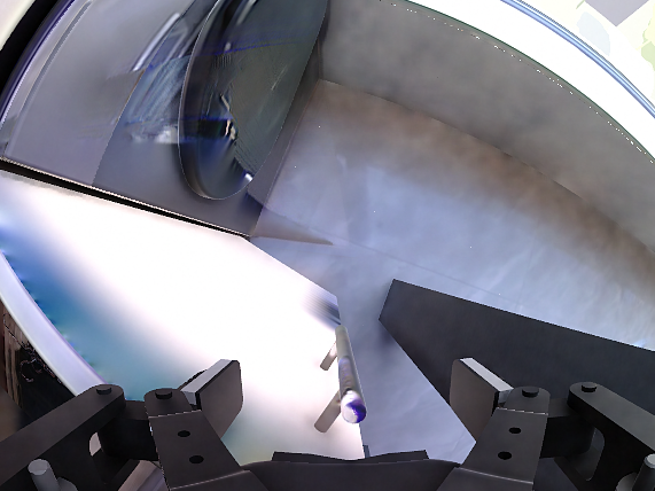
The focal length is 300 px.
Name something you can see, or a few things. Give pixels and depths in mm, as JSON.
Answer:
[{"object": "washing machine door", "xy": [277, 18], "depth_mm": 384}]

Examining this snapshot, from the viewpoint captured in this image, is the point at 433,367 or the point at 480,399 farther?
the point at 433,367

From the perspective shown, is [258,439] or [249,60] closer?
[258,439]

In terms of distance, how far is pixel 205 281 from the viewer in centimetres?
27.2

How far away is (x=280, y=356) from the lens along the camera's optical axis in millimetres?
211

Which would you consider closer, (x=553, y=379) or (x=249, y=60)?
(x=553, y=379)

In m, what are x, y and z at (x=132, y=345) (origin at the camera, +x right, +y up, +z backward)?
(-0.088, -0.044, -0.112)

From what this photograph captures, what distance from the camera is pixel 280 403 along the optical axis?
0.146 m

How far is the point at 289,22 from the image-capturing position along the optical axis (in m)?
0.431

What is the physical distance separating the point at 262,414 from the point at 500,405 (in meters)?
0.105

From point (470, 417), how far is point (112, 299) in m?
0.174

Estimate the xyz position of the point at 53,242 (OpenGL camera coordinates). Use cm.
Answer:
(-16.6, 0.3, -13.1)

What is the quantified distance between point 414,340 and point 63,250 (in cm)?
56.5

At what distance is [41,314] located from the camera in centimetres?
8.3

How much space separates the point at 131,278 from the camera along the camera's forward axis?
0.172 metres

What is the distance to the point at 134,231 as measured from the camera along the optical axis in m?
0.265

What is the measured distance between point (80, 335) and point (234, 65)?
380 mm

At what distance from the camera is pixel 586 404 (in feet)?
0.161
